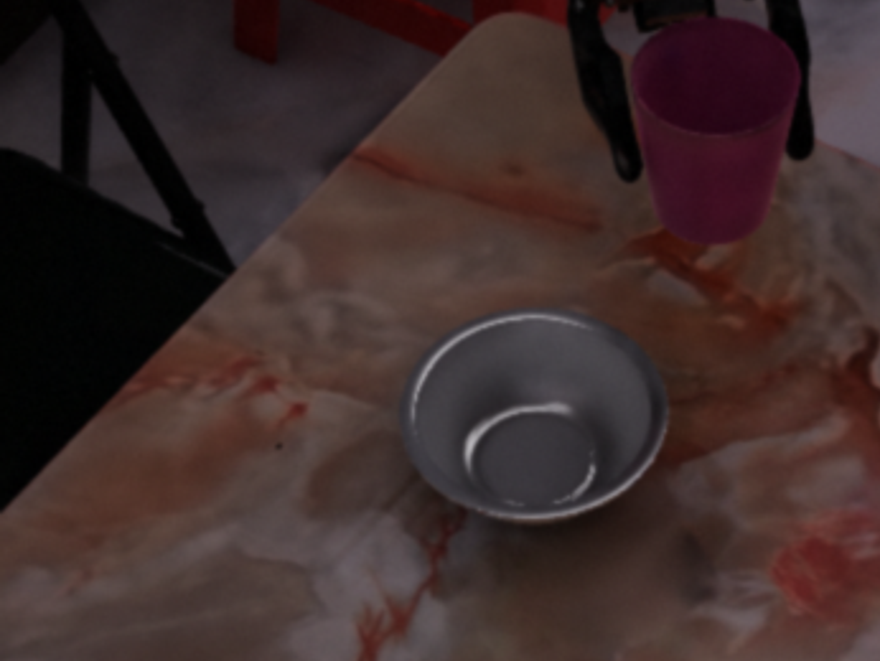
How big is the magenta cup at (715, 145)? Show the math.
Real span ≈ 10.3 cm
Edges: (715, 15), (715, 244)
Apparent span = 244 − 15 = 229 px
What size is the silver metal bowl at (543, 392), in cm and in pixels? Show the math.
Real span ≈ 12.6 cm
Edges: (399, 415), (668, 415)
Apparent span = 668 − 399 = 269 px
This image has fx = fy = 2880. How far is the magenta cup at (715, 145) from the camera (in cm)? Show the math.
Distance from the camera = focal length × real span / apparent span = 2880 × 10.3 / 229 = 129.5 cm
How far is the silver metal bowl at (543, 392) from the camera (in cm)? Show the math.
Distance from the camera = focal length × real span / apparent span = 2880 × 12.6 / 269 = 134.9 cm
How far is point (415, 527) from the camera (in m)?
1.363
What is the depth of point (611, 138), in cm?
128.6
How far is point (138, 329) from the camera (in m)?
1.855
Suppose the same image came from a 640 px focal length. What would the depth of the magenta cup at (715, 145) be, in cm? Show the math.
Distance from the camera = focal length × real span / apparent span = 640 × 10.3 / 229 = 28.8 cm
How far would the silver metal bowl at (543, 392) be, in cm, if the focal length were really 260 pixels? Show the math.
Distance from the camera = focal length × real span / apparent span = 260 × 12.6 / 269 = 12.2 cm
